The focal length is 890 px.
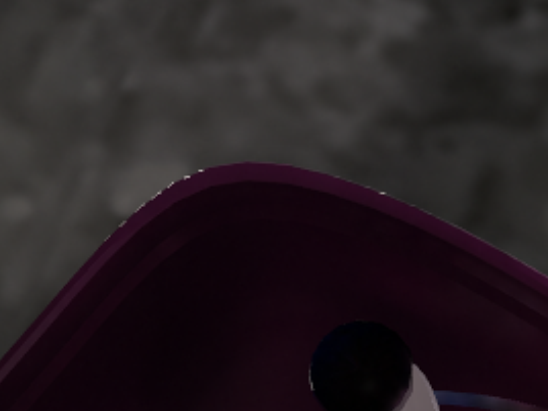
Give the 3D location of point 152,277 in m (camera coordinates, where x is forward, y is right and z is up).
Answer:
(0.111, -0.015, -0.009)

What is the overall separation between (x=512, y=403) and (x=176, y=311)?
46 mm

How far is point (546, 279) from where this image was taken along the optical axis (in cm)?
9.7

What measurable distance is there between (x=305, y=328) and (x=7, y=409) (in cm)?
4.1

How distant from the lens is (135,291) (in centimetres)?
11.1

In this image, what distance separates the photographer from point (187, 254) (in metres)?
0.11

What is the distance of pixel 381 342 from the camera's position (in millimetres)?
110

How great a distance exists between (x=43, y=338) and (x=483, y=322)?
5.3 cm

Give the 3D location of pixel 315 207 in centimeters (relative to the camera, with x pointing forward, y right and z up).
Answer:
(10.7, 0.5, 0.0)

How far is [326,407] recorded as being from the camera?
11.0cm

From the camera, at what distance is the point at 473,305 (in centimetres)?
10.7

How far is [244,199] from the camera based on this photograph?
109 mm

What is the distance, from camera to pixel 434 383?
4.81 inches

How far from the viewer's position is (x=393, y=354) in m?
0.11

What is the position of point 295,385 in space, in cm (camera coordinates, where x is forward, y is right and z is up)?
(12.5, 0.3, -2.6)
